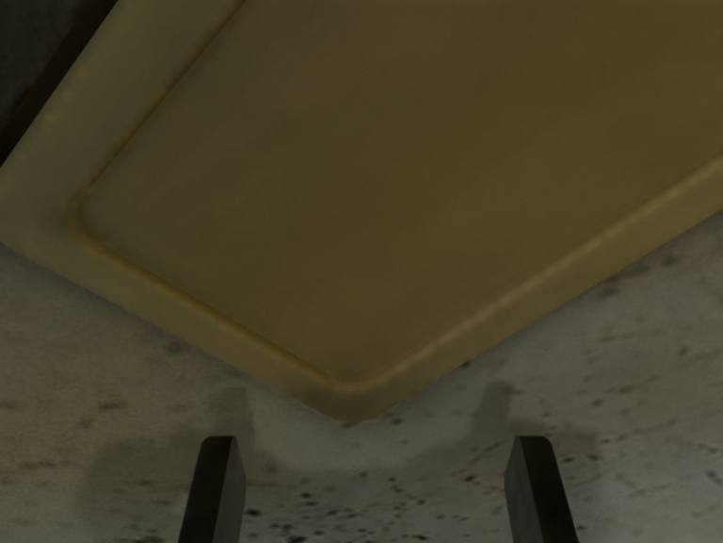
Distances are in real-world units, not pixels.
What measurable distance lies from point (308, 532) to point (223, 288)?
0.363ft

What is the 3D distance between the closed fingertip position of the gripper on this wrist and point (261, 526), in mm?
77

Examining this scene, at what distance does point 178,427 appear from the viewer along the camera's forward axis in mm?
143

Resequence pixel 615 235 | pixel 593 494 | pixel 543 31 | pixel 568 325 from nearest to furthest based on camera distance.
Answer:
1. pixel 543 31
2. pixel 615 235
3. pixel 568 325
4. pixel 593 494

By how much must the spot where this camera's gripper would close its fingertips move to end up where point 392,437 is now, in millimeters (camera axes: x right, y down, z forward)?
(5, 7, 26)

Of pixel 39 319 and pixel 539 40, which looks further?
pixel 39 319

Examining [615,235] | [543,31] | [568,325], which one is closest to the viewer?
[543,31]

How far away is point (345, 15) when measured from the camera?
7.6 cm

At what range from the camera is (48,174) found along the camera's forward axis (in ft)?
0.285

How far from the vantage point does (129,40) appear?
0.075 m

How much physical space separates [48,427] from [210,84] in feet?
0.336

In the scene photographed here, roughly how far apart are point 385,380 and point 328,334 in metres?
0.018

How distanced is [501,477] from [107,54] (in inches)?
5.75

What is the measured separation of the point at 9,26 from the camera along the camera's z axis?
79 mm

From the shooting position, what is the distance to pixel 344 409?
0.130m

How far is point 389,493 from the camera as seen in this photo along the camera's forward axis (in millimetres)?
169

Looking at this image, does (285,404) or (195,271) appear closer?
(195,271)

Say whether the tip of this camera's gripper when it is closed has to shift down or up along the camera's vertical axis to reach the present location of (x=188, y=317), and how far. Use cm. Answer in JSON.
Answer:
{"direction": "up", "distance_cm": 2.8}

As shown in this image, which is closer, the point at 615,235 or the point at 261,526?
the point at 615,235

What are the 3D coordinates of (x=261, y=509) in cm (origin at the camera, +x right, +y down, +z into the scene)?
(-3.0, 7.1, 17.2)

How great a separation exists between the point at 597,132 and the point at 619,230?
0.78 inches

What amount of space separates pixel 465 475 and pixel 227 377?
77 millimetres

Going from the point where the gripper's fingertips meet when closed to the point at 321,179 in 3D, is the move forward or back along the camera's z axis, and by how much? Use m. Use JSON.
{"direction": "back", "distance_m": 0.032}

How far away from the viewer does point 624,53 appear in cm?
8.1

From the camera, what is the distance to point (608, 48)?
0.263 ft

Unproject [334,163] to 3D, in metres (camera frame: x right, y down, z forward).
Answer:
(-0.004, -0.017, 0.090)

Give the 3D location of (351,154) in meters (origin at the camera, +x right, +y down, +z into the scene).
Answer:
(-0.002, -0.018, 0.089)
